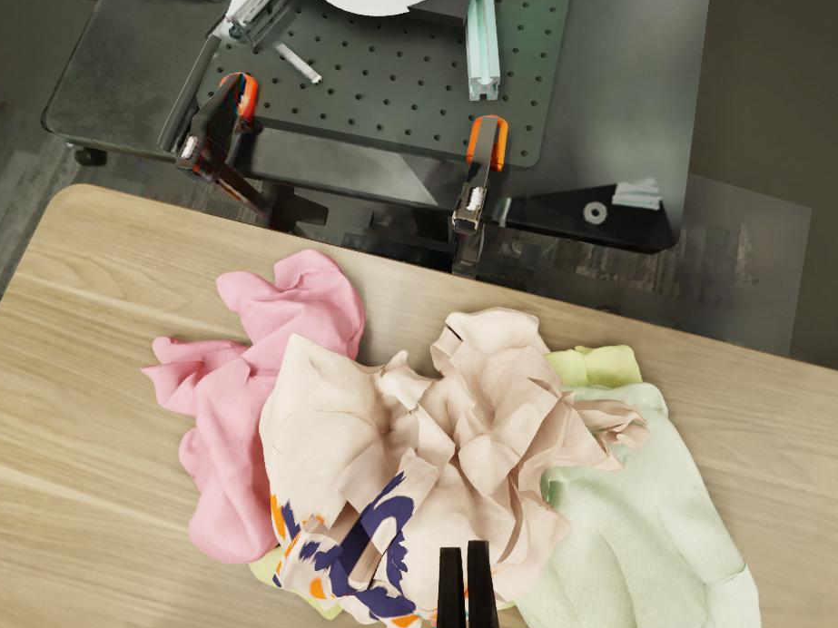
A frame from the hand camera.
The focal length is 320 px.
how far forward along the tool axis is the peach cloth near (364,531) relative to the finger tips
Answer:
About 8 cm
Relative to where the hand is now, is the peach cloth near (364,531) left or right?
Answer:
Left
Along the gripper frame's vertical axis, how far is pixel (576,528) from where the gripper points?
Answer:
Down 6 cm
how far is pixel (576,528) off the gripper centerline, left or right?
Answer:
Right 9 cm
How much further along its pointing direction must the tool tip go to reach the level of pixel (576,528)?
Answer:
About 13 cm
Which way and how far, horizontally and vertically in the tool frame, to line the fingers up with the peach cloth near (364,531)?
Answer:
Left 5 cm, then down 3 cm
